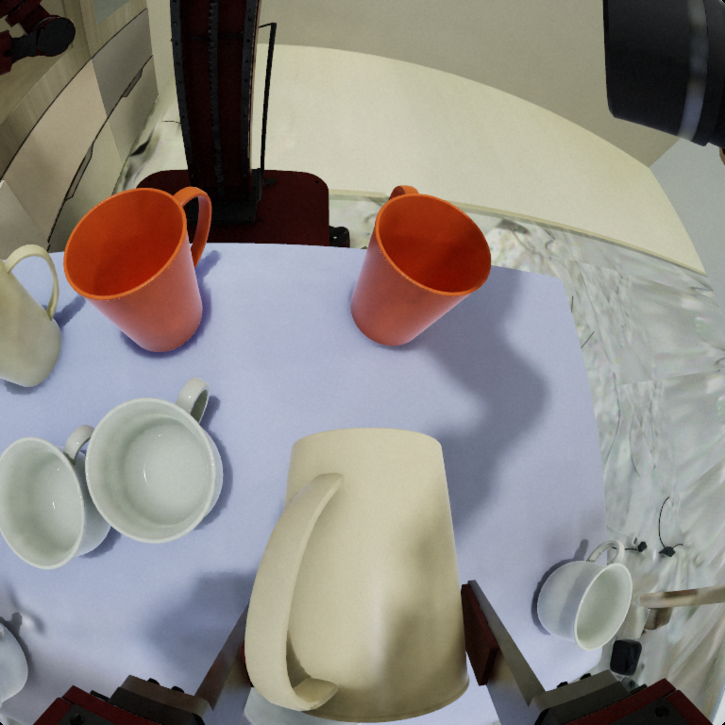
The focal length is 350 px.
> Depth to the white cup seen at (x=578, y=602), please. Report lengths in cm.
I'd say 20.0 cm.
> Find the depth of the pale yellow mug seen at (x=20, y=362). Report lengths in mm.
174 mm.
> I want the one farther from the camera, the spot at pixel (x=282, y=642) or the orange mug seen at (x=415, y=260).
The orange mug seen at (x=415, y=260) is the more distant one.
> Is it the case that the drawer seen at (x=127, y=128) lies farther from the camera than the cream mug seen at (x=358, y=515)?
Yes
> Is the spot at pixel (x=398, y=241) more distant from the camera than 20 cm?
Yes
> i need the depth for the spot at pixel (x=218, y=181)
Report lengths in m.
Approximately 0.669 m.
